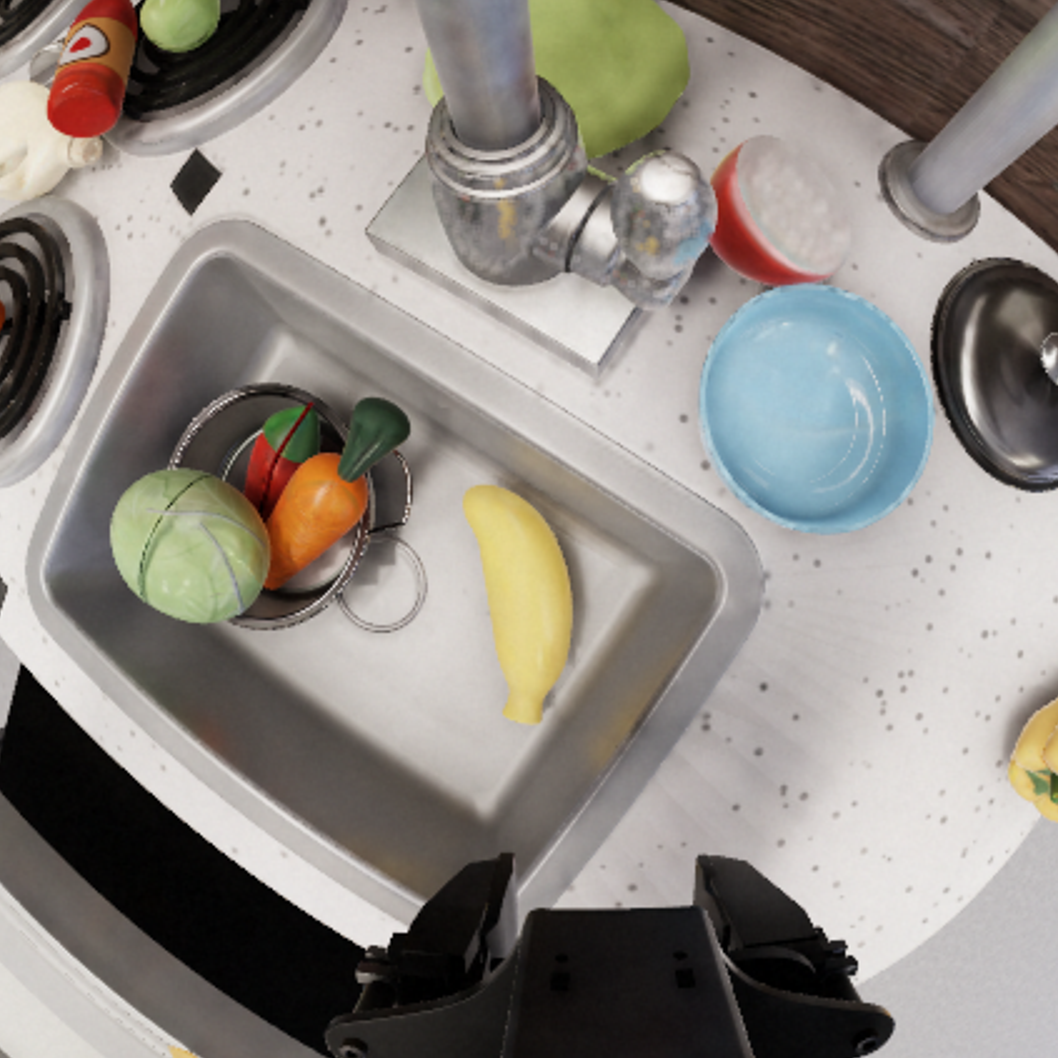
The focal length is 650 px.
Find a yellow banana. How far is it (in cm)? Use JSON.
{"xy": [539, 571], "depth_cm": 23.9}
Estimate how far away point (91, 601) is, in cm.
22.0
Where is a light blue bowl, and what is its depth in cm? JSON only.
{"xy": [786, 398], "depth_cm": 20.5}
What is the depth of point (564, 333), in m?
0.190
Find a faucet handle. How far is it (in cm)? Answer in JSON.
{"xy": [656, 221], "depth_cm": 10.9}
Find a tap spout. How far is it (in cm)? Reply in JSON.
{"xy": [488, 63], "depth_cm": 10.0}
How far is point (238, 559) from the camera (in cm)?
20.5
